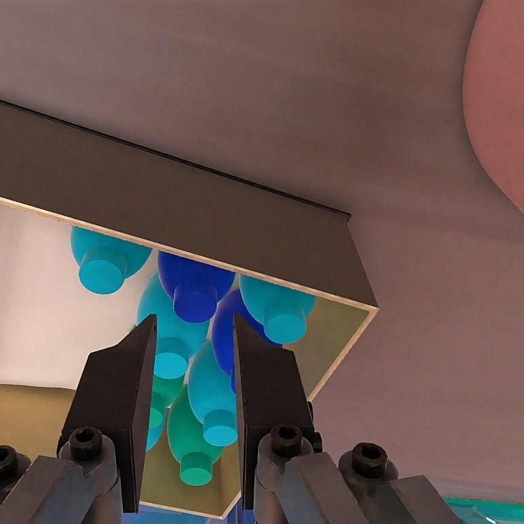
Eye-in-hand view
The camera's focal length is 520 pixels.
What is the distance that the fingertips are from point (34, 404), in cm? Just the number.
11.7
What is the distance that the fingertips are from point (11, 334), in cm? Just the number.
10.6
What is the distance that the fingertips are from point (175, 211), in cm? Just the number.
3.3
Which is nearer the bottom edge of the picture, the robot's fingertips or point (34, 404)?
point (34, 404)
